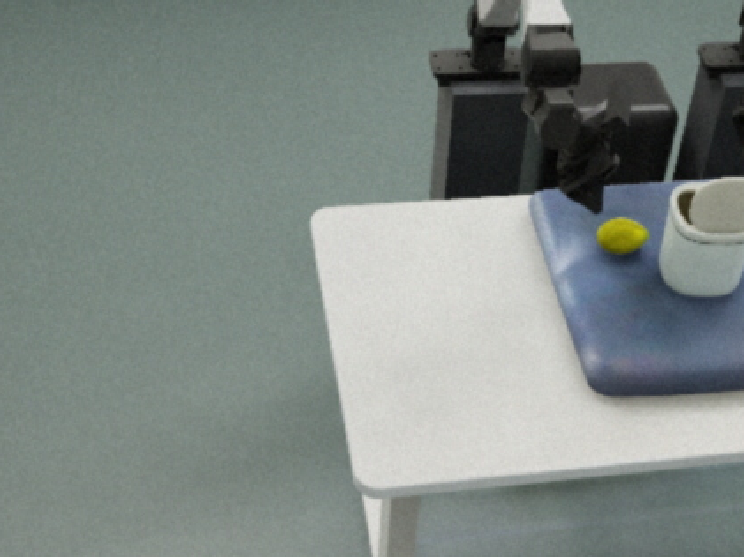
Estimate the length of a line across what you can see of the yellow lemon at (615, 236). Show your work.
Real span ≈ 8.1 cm
Edges: (597, 236), (648, 236)
Span in pixels = 648 - 597 = 51 px
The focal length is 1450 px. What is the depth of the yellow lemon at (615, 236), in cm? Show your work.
Depth = focal length * real span / span in pixels = 1450 * 8.1 / 51 = 230.3 cm
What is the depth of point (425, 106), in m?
3.73
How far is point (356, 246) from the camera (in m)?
2.33
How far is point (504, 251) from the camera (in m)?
2.36
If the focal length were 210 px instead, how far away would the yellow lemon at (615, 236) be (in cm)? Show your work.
Depth = focal length * real span / span in pixels = 210 * 8.1 / 51 = 33.4 cm
